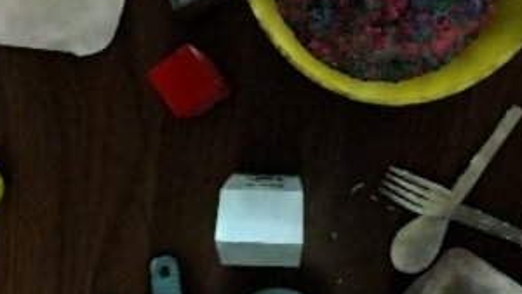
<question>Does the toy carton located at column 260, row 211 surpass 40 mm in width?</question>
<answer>Yep.</answer>
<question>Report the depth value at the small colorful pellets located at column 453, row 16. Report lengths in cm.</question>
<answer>21.8</answer>
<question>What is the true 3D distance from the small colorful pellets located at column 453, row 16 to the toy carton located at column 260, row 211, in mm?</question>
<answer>164</answer>
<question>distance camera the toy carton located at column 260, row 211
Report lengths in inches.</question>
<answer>8.6</answer>
